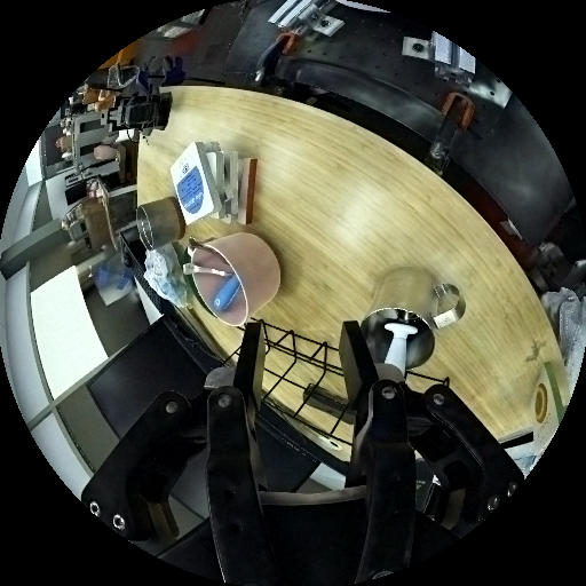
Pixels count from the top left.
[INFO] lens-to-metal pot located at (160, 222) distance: 355 mm
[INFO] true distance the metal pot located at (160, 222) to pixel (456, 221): 493 mm
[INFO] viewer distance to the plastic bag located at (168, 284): 476 mm
